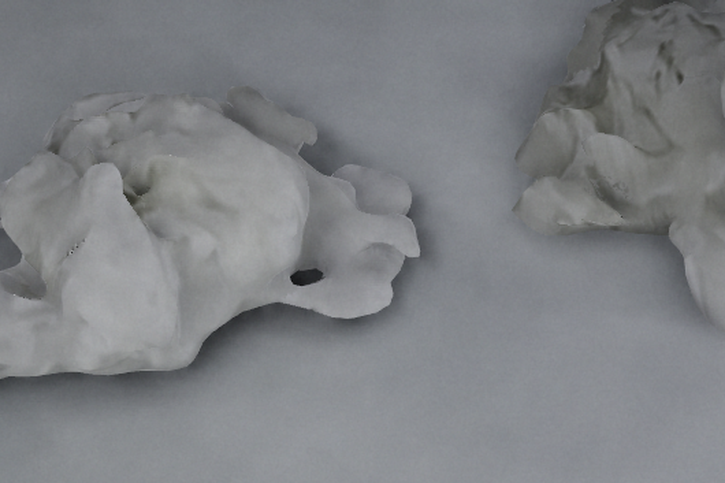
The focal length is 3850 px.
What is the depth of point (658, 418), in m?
0.602
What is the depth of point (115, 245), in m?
0.585
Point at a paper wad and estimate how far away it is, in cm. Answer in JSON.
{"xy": [132, 281], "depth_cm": 58.5}
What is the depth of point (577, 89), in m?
0.640
